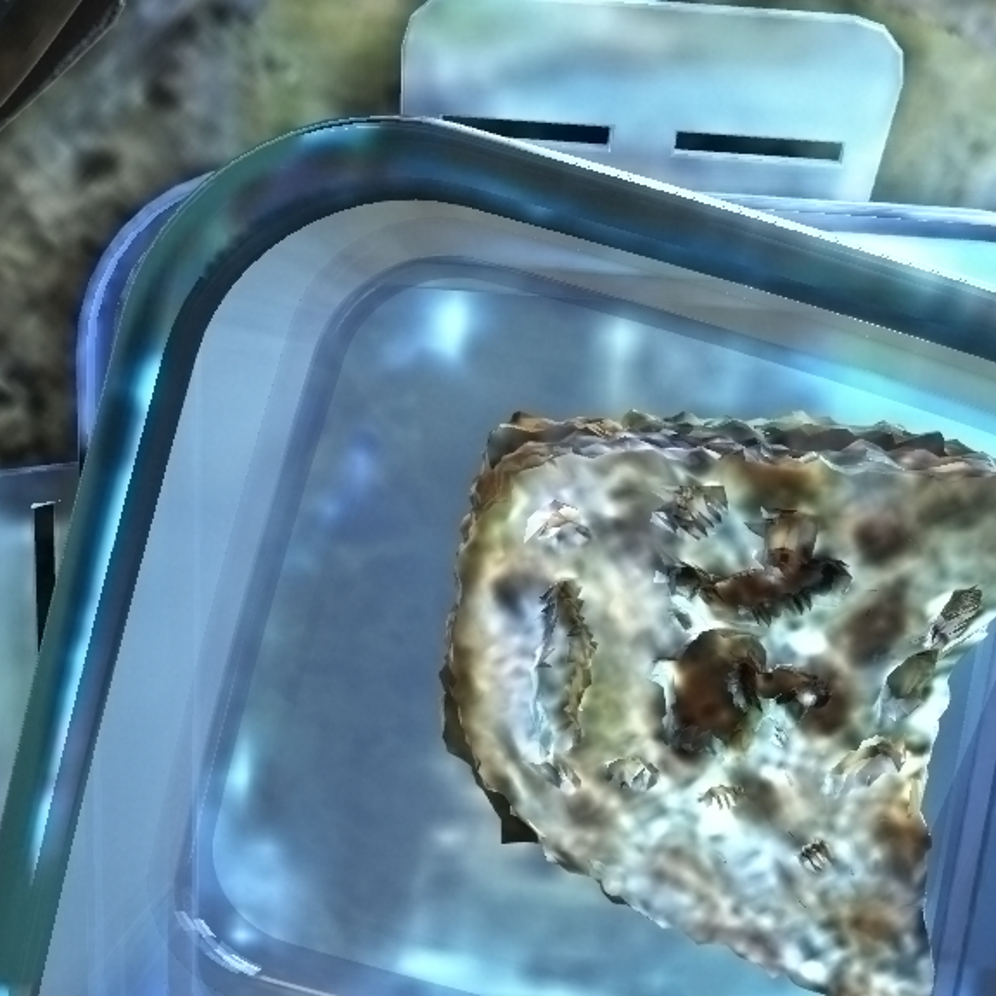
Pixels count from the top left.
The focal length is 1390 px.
[request] Give me the in-plane correction for aiming the gripper at the spot at pixel <137, 7>.
A. right: 5.5 cm / up: 8.1 cm B. left: 5.5 cm / down: 8.1 cm C. left: 5.5 cm / up: 8.1 cm D. right: 5.5 cm / down: 8.1 cm
[reply] C
[request] fingertips to the spot at pixel <137, 7>, forward component along the tool axis only?
A. 19.2 cm B. 10.8 cm
[reply] B
[request] Quick one: fingertip distance to the spot at pixel <801, 109>?
A. 12.6 cm B. 6.6 cm
[reply] A
[request] For alignment with the spot at pixel <829, 542>, would you move the gripper left or right?
A. right B. left
[reply] A
[request] What is the distance between the camera and the spot at pixel <829, 542>?
A. 18.8 cm B. 38.9 cm
[reply] A
